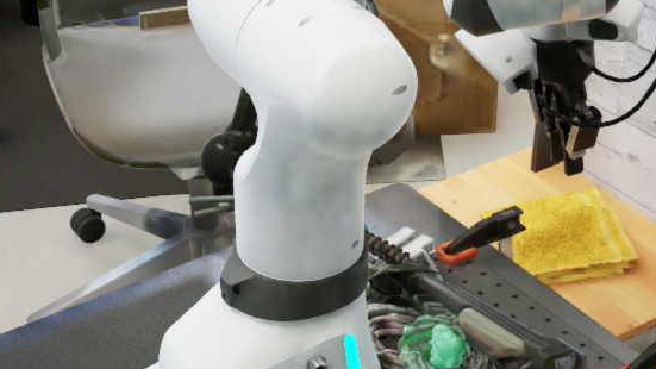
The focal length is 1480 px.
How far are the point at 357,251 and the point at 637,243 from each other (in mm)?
757

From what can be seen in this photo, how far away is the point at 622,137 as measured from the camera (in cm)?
197.3

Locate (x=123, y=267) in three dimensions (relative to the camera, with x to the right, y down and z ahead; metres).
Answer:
(-0.369, 0.149, 2.672)

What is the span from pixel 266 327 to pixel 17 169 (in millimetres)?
2075

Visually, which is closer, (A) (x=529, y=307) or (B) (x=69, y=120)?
(A) (x=529, y=307)

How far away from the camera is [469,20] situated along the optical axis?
1.486 metres

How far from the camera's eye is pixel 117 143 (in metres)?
2.340

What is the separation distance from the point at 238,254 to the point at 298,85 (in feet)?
0.763

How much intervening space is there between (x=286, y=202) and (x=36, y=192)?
6.677ft

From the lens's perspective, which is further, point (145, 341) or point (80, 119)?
point (80, 119)

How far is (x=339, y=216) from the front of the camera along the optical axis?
1.217 meters

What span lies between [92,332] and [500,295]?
1.396 feet

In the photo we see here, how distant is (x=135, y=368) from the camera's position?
148.1 centimetres

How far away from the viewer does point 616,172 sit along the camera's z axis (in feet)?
6.565

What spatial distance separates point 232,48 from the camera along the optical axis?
1.163 m

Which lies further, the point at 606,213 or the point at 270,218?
the point at 606,213

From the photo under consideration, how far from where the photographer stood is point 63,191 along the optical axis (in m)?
3.147

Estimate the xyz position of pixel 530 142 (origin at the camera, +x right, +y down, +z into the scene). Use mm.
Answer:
(447, -93, 3283)

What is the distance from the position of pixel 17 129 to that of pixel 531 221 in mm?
1742

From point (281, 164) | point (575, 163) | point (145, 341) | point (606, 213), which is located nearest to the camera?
point (281, 164)

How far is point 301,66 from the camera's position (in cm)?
108.9

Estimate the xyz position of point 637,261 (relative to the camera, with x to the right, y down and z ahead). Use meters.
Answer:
(0.392, 0.097, 1.886)

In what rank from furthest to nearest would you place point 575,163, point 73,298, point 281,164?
point 73,298
point 575,163
point 281,164
